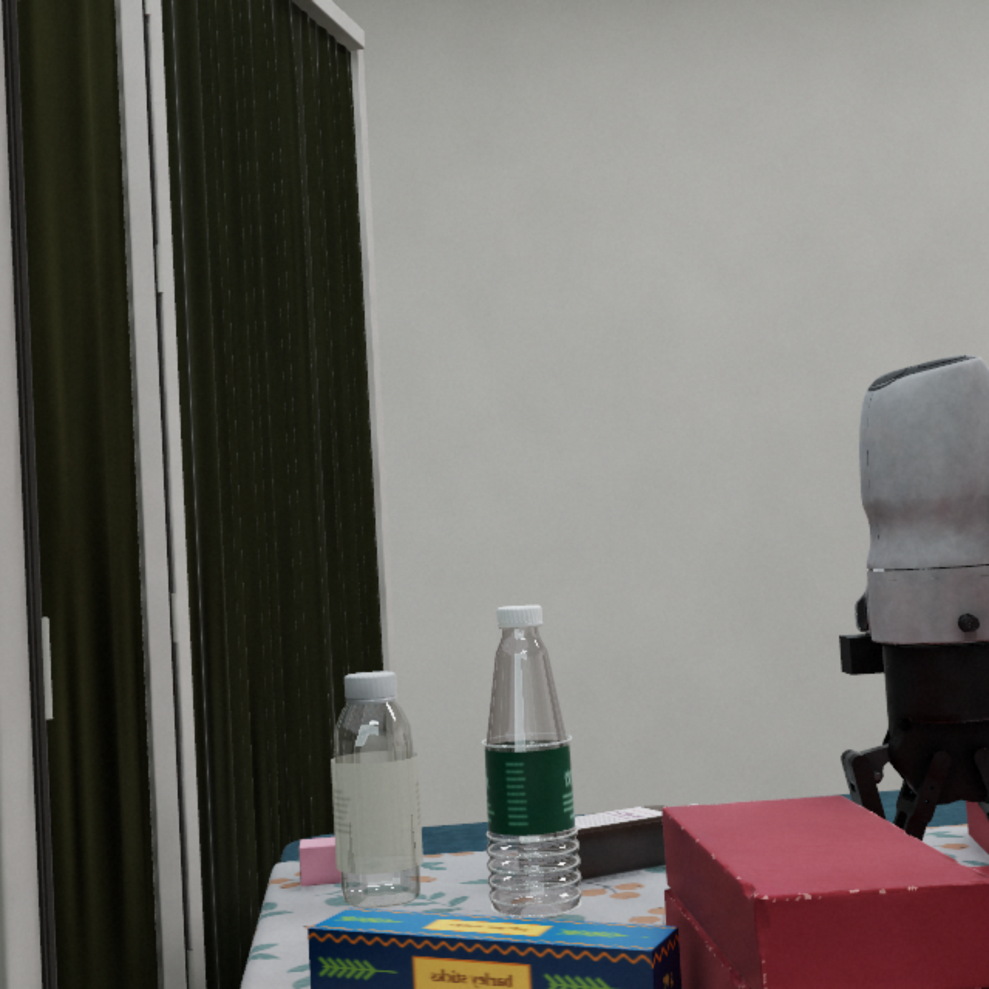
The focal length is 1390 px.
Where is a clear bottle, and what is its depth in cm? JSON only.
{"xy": [373, 750], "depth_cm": 104.2}
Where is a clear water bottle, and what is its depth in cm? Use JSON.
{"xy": [533, 748], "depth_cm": 98.4}
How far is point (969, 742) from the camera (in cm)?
87.1
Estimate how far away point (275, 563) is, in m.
1.480
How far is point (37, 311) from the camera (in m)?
1.208
